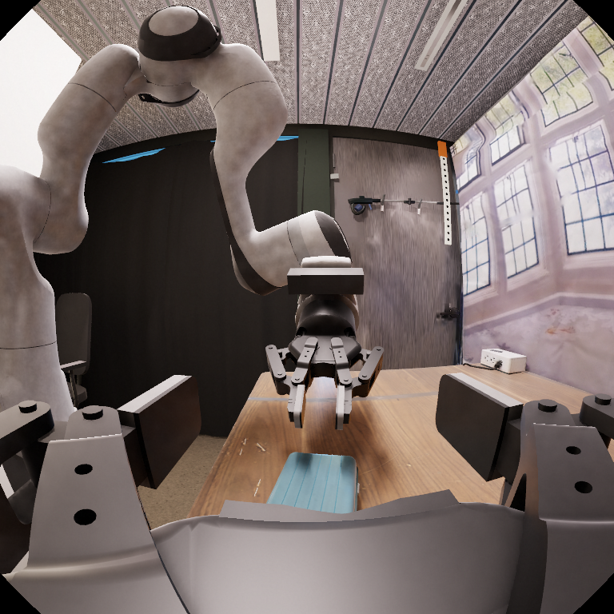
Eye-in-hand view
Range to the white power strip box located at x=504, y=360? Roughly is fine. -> Maybe 0.63 m.
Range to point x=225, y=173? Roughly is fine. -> Maybe 0.37 m.
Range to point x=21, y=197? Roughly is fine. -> Maybe 0.20 m.
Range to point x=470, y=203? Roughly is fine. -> Maybe 0.86 m.
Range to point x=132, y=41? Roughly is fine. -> Maybe 0.78 m.
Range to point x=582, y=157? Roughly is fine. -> Maybe 0.33 m.
